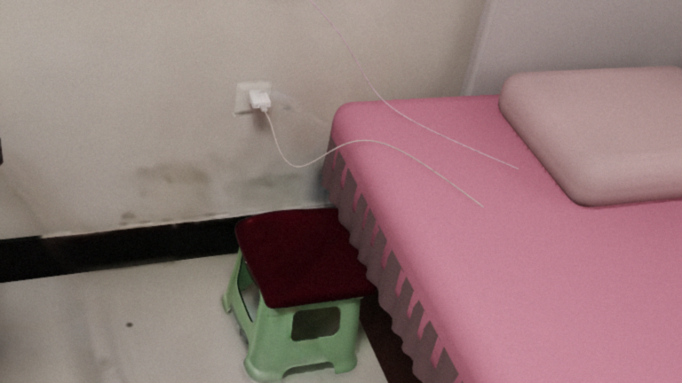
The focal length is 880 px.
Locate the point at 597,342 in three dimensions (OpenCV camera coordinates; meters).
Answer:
(0.468, 0.276, 1.602)

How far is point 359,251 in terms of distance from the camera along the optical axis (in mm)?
2036

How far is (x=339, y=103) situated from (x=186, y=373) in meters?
0.752

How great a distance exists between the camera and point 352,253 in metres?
2.038

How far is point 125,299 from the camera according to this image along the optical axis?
2187 millimetres

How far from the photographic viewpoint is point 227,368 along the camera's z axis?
2066 mm

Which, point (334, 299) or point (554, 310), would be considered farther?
point (334, 299)

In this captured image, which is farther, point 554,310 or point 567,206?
point 567,206

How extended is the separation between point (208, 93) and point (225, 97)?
4.4 cm

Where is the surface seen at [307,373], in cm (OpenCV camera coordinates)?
(-7.9, 43.5, 209.1)

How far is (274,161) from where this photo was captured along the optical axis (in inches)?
88.19

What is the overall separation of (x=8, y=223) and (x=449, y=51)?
3.781 feet

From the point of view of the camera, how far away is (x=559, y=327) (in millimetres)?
1618

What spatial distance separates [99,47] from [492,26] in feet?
3.014

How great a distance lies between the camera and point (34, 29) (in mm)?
1796

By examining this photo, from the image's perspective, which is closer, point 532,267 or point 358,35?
point 532,267

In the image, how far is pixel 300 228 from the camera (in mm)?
2075
